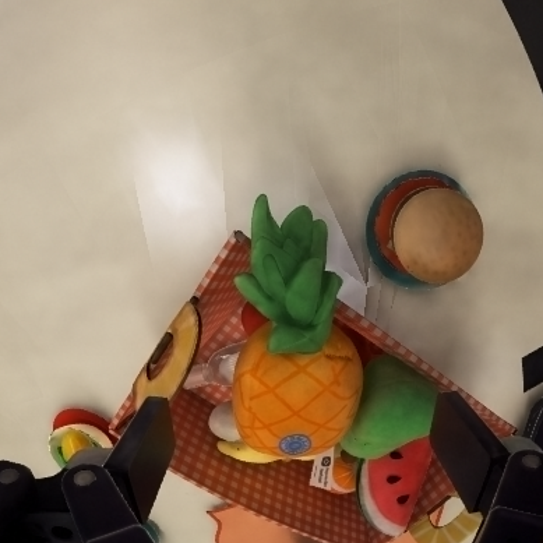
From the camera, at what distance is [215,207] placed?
0.297m

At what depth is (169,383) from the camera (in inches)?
7.65

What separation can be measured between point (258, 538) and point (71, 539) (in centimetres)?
42.7

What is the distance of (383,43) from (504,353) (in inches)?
12.67

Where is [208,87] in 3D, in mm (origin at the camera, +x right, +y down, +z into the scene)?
(-53, -151, 275)

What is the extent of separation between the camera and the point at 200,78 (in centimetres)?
27.3

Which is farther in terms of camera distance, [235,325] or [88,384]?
[88,384]

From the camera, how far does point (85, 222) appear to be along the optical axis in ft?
0.993

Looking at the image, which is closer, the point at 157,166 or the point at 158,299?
the point at 157,166

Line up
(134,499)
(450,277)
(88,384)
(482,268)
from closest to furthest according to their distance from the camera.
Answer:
(134,499) < (450,277) < (482,268) < (88,384)

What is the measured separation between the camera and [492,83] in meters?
0.263

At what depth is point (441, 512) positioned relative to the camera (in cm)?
37.1

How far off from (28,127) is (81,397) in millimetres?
280

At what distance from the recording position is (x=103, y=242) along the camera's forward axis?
30.6 centimetres

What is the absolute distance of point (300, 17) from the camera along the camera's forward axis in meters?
0.258

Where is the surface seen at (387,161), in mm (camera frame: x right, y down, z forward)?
(96, -90, 284)

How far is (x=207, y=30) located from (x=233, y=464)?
0.367 m
